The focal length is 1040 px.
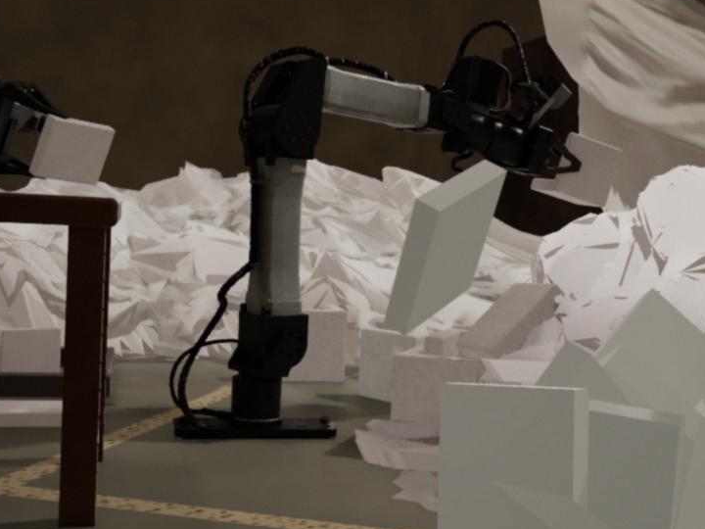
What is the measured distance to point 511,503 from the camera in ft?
1.842

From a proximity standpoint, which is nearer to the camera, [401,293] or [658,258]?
[401,293]

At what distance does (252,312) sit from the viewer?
4.362 ft

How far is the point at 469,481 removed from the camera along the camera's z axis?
22.78 inches

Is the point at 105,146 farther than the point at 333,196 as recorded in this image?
No

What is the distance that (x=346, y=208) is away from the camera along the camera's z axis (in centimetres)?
321.0

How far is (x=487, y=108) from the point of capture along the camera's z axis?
1.475 m

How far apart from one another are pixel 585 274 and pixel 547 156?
285 mm

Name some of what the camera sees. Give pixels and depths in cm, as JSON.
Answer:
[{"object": "brown stand", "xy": [3, 385], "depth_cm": 147.1}]

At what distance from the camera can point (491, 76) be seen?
1.462 metres

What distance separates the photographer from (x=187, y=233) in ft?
6.920

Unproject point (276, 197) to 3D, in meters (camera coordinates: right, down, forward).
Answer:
(-0.093, -0.082, 1.273)

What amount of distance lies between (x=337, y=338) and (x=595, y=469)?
3.765 ft

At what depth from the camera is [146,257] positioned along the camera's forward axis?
6.742 ft

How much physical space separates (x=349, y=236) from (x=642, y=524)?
226.7 cm

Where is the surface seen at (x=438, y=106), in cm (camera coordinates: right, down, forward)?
(11.6, -21.4, 140.1)

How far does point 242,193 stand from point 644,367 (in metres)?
2.440

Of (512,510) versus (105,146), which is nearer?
(512,510)
